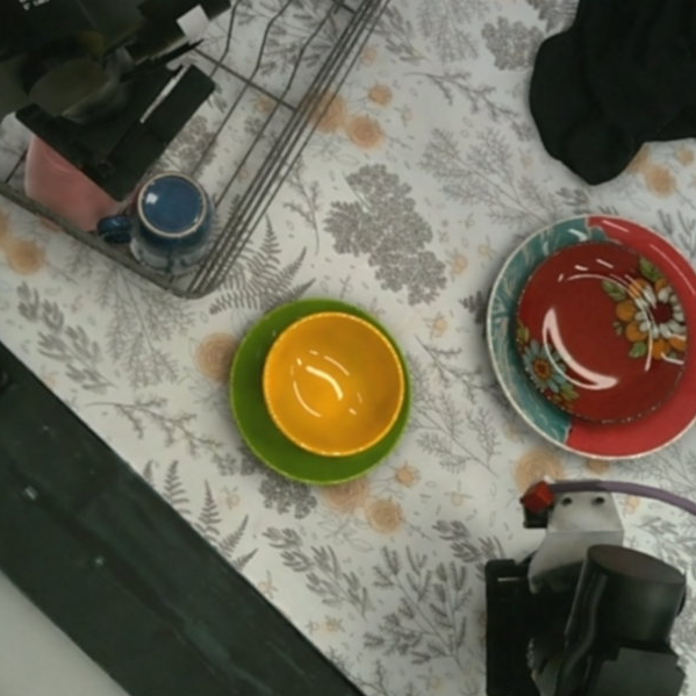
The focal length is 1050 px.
the dark red floral plate near (579, 330) vs the dish rack near (18, 199) farther:
The dark red floral plate.
point (630, 268) vs point (45, 107) farther:
Point (630, 268).
point (542, 271) vs the blue cup near (169, 206) farther:
Point (542, 271).
distance camera to the yellow-orange bowl near (321, 404):
85.3 cm.
point (494, 222) range from camera:
94.2 cm.
Euclidean the yellow-orange bowl near (321, 404)–the dish rack near (18, 199):
28.5 cm.
depth at point (687, 187):
99.3 cm.
